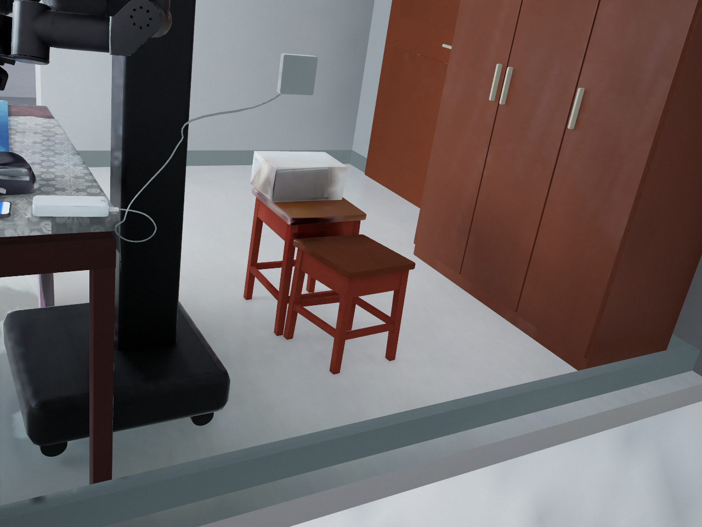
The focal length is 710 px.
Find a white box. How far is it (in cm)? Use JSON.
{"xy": [300, 178], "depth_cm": 276.1}
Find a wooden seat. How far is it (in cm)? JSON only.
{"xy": [316, 216], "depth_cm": 267.8}
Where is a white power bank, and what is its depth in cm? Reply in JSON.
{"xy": [101, 210], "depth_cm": 151.4}
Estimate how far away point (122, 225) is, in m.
1.97
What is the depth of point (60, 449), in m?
1.97
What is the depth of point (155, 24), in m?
1.46
